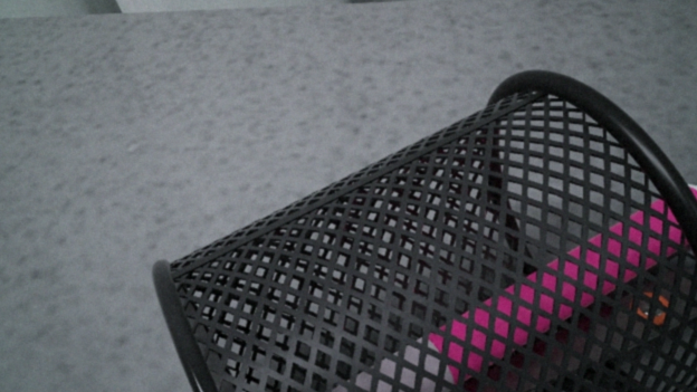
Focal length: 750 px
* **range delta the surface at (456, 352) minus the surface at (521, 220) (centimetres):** 5
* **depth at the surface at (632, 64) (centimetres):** 31
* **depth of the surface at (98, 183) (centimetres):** 30
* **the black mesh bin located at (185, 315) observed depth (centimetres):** 14
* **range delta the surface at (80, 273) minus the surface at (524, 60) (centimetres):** -5
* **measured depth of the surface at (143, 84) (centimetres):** 34
